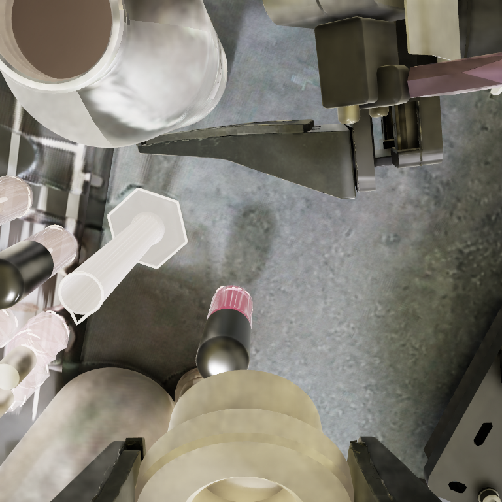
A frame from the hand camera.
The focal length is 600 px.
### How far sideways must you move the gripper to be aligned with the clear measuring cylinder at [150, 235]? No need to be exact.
5 cm to the left

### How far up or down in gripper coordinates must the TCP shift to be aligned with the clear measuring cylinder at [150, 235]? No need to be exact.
5 cm down

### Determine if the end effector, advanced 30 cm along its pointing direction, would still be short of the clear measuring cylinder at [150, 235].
no

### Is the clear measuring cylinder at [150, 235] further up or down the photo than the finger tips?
up

